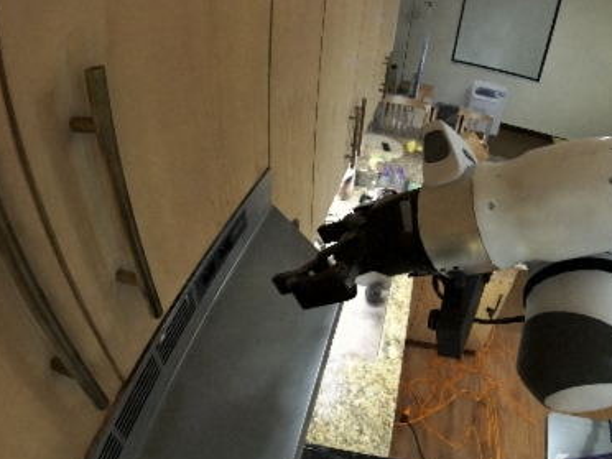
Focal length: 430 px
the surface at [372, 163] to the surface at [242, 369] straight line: 184.1 cm
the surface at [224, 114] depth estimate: 45.0 cm
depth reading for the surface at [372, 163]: 218.0 cm
